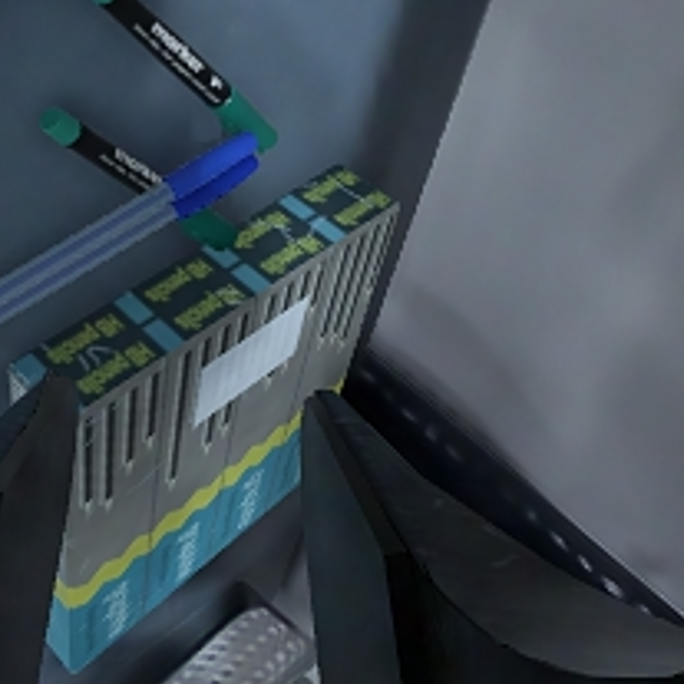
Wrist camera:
The depth of the surface at 358,583 is 4.1 inches.
The depth of the green-capped black pen seen at 64,133 is 10.4 inches.
The depth of the surface at 259,398 is 17.9 inches.
The depth of the surface at 431,573 is 3.4 inches.
The depth of the surface at 193,408 is 15.8 inches.
